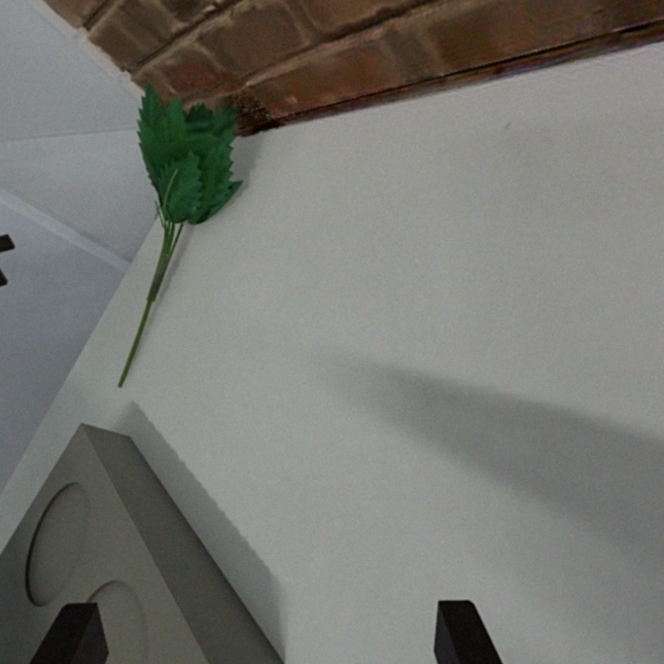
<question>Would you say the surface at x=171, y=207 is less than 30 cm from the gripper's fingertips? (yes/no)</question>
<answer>No.</answer>
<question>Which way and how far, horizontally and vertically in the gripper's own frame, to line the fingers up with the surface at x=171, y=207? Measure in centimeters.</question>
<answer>Shift 12.0 cm left and 6.6 cm up.</answer>
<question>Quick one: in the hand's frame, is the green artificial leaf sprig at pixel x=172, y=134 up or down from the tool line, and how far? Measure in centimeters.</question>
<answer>Just 13.6 cm up.</answer>
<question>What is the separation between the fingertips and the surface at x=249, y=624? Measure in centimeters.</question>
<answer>17.1 cm.</answer>
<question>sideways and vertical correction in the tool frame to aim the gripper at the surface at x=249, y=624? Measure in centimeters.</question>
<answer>It's 1.8 cm left and 13.5 cm down in the gripper's frame.</answer>
